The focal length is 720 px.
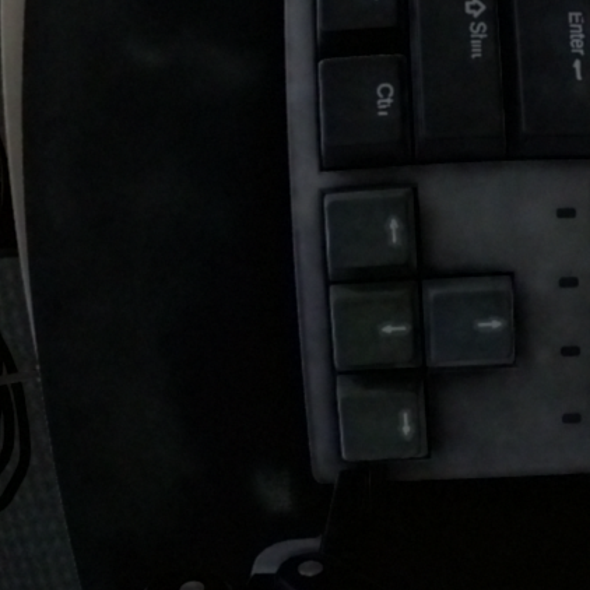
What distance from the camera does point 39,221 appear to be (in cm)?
18.1

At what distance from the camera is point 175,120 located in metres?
0.173

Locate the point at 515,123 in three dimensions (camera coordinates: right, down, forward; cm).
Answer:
(4.2, -3.5, 13.4)

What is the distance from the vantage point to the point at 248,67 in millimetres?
170

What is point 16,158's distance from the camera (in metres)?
0.184

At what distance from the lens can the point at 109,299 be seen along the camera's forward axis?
0.585 ft

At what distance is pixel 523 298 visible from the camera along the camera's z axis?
141 mm

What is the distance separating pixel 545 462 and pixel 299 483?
0.062 metres

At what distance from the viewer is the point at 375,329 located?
139mm

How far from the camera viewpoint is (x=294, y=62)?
0.491 ft

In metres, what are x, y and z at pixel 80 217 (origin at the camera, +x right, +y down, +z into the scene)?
(-0.055, -0.021, 0.179)

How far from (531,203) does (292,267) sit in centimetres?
5.8

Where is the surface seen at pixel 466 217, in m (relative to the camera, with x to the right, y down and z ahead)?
(0.034, -0.016, 0.143)

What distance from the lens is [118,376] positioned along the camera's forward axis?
17.9 centimetres
